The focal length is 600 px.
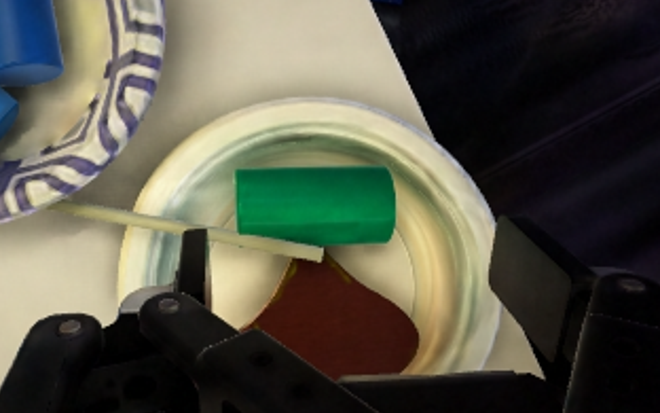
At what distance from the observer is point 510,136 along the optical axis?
110.0 cm

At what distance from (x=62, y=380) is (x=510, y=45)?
110.6 cm

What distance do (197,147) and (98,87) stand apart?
0.159 ft

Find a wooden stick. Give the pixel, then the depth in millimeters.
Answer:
(132, 221), 220 millimeters

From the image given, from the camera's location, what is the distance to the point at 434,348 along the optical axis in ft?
0.849

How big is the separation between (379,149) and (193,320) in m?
0.155

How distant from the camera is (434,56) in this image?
107.7cm

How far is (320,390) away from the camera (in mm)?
86

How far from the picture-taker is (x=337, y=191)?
0.231 m

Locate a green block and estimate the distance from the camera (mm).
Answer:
(286, 204), 226 mm

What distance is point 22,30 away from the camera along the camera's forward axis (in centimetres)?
20.6

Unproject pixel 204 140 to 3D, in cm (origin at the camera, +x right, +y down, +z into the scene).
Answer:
(-5.0, -2.5, 23.2)

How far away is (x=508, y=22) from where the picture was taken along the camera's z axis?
110.6 cm

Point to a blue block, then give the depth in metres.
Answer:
(17,39), 0.205 metres

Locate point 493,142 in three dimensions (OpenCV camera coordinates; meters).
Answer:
(0.260, -0.102, 1.093)

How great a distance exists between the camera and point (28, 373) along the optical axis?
0.299ft
